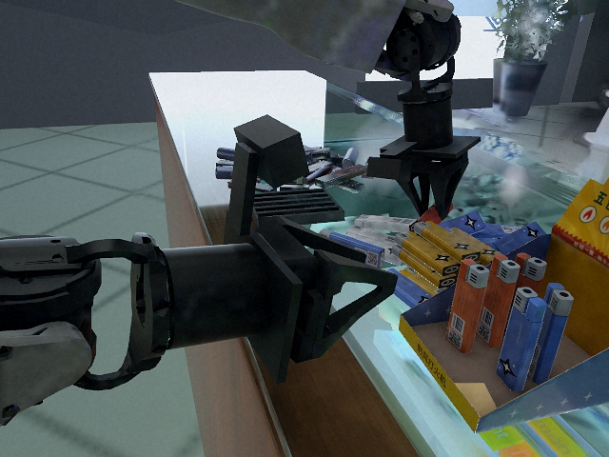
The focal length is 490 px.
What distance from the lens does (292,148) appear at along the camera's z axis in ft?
0.833

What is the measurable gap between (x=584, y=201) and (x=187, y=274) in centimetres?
36.4

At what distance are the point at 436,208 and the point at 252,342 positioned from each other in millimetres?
408

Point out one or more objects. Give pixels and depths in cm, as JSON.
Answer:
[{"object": "yellow lighter", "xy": [443, 267], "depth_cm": 49.5}, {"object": "orange lighter", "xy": [468, 302], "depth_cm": 40.7}, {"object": "blue lighter", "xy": [527, 317], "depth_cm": 36.1}]

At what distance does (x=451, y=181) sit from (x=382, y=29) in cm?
21.2

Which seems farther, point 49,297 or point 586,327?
point 586,327

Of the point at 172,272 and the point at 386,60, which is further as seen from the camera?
the point at 386,60

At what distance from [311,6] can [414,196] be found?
0.855 feet

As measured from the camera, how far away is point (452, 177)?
62.0 cm

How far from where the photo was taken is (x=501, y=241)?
0.557m

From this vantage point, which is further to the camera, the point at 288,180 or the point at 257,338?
the point at 257,338

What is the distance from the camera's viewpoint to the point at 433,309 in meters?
0.458

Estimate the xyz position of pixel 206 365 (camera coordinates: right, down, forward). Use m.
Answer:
(-0.203, 0.282, 1.007)

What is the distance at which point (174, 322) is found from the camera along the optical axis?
0.840ft

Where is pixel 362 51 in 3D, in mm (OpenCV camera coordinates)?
(62, -191, 530)

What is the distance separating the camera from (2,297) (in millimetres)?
208

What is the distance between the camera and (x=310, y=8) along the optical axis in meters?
0.497

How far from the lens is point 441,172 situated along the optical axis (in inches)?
22.44
